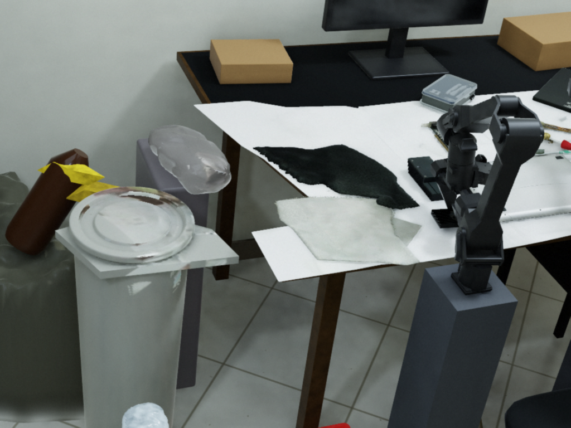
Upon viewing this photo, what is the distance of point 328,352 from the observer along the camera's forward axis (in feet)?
7.640

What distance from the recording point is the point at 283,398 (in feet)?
8.872

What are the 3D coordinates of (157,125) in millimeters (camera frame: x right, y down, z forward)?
(-385, -266, 2822)

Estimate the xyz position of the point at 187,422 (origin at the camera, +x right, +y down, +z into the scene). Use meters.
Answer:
(-0.271, 0.576, 2.588)

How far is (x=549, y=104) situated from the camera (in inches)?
103.88

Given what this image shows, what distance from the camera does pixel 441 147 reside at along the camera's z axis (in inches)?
93.52

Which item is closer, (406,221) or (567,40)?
(406,221)

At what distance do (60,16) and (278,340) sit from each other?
1.157 meters

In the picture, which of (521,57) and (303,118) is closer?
(303,118)

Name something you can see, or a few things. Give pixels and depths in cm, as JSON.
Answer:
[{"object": "black cloth", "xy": [332, 168], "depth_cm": 222.1}, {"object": "grey cloth", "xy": [327, 234], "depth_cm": 199.6}, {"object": "plastic bag", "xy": [209, 163], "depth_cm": 223.3}, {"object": "cardboard box", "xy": [231, 64], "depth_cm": 251.2}]

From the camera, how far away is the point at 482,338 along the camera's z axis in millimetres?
1915

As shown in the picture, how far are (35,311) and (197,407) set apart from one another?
1.865 feet

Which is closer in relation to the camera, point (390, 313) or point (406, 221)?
point (406, 221)

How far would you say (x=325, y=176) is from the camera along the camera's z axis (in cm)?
218.6

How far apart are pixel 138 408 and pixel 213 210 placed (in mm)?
1287

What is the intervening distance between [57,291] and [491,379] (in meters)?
1.061

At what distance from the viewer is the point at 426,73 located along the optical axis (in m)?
2.710

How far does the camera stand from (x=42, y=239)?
2342mm
